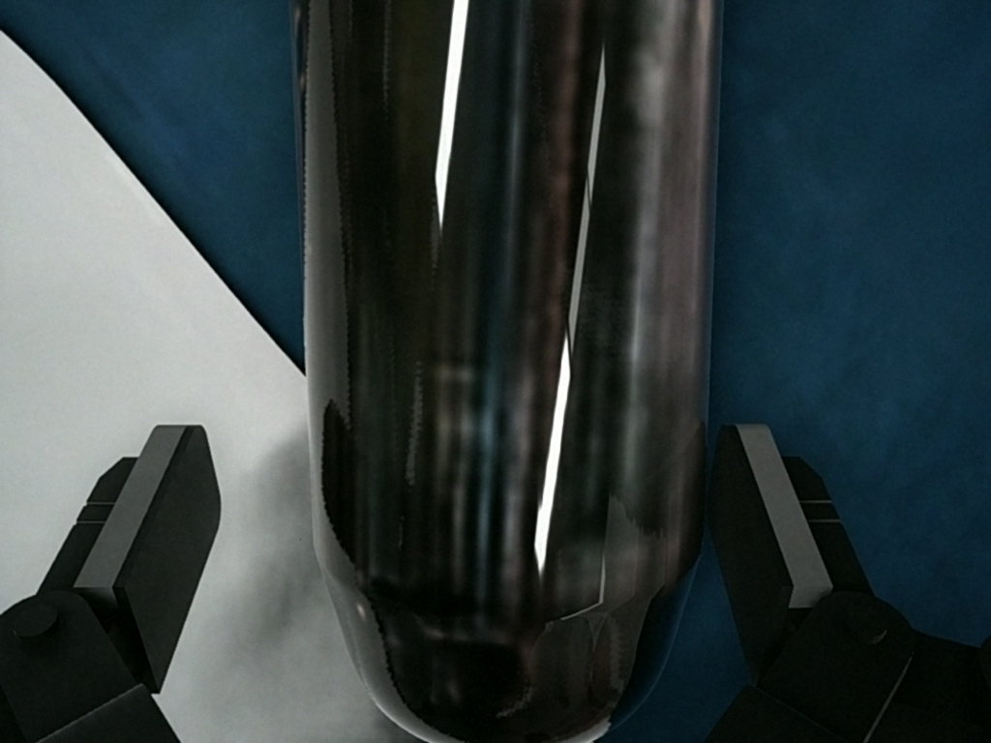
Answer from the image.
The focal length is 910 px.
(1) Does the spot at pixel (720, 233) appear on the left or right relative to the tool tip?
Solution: right
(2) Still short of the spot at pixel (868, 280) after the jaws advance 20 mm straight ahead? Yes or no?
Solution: yes
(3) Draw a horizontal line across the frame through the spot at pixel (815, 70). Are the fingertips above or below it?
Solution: below
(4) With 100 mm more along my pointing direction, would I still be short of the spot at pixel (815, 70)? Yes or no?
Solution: no
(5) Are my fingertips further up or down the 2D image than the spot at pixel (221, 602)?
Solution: up
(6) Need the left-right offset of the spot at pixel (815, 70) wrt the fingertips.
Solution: 67 mm right
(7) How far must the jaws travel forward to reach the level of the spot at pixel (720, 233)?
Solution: roughly 40 mm
